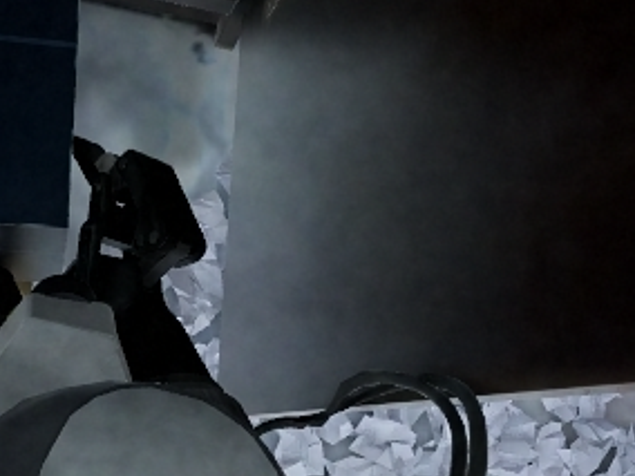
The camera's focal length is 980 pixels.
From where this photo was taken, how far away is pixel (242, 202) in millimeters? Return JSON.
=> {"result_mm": 717}
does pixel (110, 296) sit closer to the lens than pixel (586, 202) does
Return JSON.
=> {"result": false}
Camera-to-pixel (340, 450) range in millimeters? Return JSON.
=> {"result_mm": 827}
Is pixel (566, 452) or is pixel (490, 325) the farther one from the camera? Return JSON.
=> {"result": "pixel (566, 452)"}
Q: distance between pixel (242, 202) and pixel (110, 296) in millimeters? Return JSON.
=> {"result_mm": 279}
